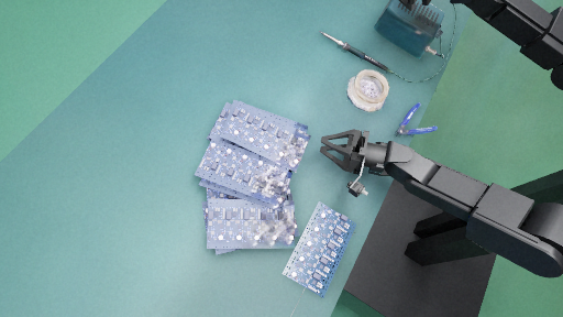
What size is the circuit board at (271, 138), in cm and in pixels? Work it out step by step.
True size: about 18.8 cm
Opposite edges: (230, 118), (303, 154)
Size in the image = sqrt((303 - 230)^2 + (154 - 118)^2) = 81 px
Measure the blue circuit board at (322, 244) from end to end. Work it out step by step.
True size: about 18.6 cm
Opposite edges: (302, 285), (339, 213)
Size in the image = sqrt((339 - 302)^2 + (285 - 213)^2) = 81 px
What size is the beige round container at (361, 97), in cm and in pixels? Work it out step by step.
True size: about 9.7 cm
Opposite edges: (354, 79), (387, 96)
Size in the image = sqrt((387 - 354)^2 + (96 - 79)^2) = 37 px
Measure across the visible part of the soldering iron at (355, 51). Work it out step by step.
True size: about 23.4 cm
Opposite edges: (320, 30), (391, 73)
Size in the image = sqrt((391 - 320)^2 + (73 - 30)^2) = 83 px
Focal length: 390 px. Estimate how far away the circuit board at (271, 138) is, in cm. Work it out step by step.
Depth = focal length * true size / size in the image = 390 * 18.8 / 81 = 90.5 cm
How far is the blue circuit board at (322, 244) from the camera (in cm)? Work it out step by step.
Depth = focal length * true size / size in the image = 390 * 18.6 / 81 = 89.6 cm
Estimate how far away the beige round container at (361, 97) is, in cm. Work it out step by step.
Depth = focal length * true size / size in the image = 390 * 9.7 / 37 = 102.2 cm
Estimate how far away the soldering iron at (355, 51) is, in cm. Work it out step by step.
Depth = focal length * true size / size in the image = 390 * 23.4 / 83 = 110.0 cm
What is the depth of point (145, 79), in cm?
92.0
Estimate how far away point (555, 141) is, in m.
2.158
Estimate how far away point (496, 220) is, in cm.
70.7
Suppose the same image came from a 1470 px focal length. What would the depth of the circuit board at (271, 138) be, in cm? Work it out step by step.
Depth = focal length * true size / size in the image = 1470 * 18.8 / 81 = 341.2 cm
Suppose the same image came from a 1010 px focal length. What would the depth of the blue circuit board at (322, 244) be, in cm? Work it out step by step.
Depth = focal length * true size / size in the image = 1010 * 18.6 / 81 = 231.9 cm
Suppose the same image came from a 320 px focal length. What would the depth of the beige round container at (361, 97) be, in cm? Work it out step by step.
Depth = focal length * true size / size in the image = 320 * 9.7 / 37 = 83.9 cm
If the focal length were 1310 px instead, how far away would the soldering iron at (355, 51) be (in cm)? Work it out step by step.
Depth = focal length * true size / size in the image = 1310 * 23.4 / 83 = 369.3 cm
